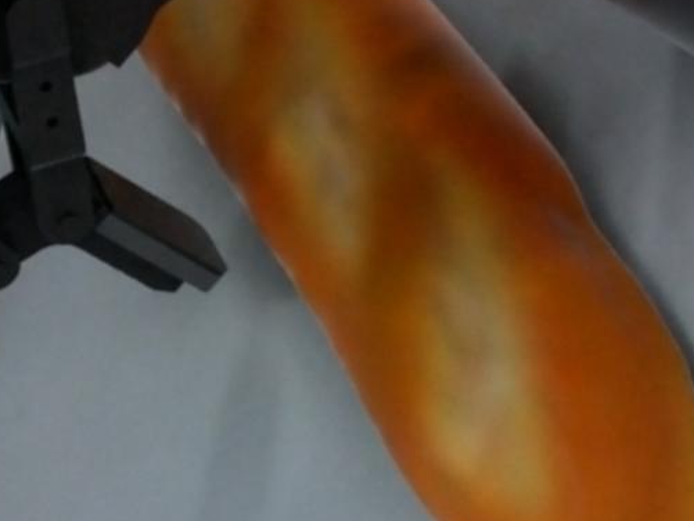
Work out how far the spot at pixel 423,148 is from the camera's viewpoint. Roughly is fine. 0.54 m
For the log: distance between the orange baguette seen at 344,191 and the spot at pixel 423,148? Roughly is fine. 0.02 m
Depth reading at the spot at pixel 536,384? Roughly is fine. 0.50 m
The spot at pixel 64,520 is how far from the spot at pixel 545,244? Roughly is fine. 0.17 m
